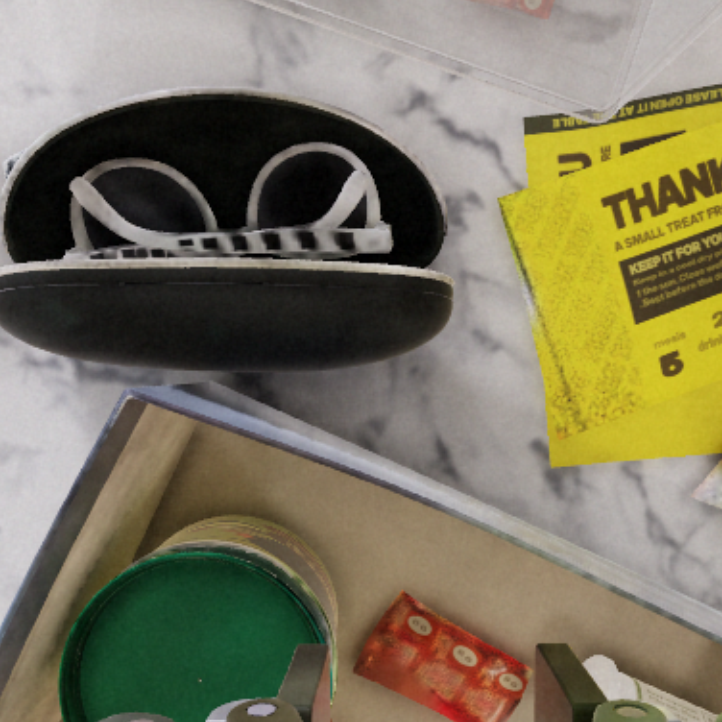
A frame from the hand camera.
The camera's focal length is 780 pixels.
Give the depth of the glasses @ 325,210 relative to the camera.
30.4 cm.
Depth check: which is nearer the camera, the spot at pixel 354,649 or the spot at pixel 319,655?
The spot at pixel 319,655 sits closer.
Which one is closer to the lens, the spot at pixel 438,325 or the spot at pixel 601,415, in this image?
The spot at pixel 438,325 is closest.
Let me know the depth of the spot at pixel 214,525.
The depth is 29.2 cm.
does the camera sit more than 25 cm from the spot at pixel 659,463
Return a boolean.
True
